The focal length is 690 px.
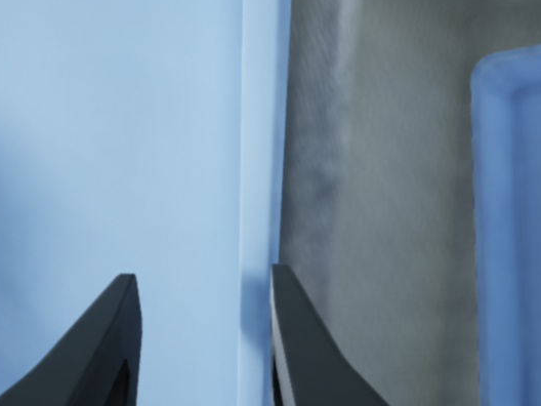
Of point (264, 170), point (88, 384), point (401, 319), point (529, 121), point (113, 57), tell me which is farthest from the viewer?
point (529, 121)

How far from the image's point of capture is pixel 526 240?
1.443ft

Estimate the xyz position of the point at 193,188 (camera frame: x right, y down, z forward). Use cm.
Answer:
(-1.9, -0.4, 16.5)

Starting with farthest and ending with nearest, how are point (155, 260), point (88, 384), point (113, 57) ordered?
1. point (155, 260)
2. point (113, 57)
3. point (88, 384)

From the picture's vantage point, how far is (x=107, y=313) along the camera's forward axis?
4.11 inches

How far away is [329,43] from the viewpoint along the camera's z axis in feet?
1.110

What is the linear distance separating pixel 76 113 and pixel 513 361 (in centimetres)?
34.8

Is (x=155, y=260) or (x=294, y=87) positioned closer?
(x=155, y=260)

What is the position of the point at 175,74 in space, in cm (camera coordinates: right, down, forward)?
(-2.1, -2.8, 15.2)

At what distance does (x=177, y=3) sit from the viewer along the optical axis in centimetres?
14.3

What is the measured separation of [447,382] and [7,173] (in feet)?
1.163

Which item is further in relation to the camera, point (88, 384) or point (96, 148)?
point (96, 148)

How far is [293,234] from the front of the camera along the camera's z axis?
0.321 metres

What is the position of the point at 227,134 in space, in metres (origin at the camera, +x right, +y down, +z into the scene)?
(-0.009, -0.015, 0.154)

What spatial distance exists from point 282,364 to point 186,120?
0.257ft

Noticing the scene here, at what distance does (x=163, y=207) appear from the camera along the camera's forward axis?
0.566ft

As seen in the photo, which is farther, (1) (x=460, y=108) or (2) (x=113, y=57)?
(1) (x=460, y=108)

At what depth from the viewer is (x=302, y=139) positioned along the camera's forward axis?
0.324m

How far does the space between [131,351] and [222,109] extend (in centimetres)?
5.8

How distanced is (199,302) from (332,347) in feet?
0.321

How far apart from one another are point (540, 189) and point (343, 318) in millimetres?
167

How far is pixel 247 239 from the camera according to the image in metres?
0.127

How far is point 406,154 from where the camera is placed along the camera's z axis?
1.338 feet
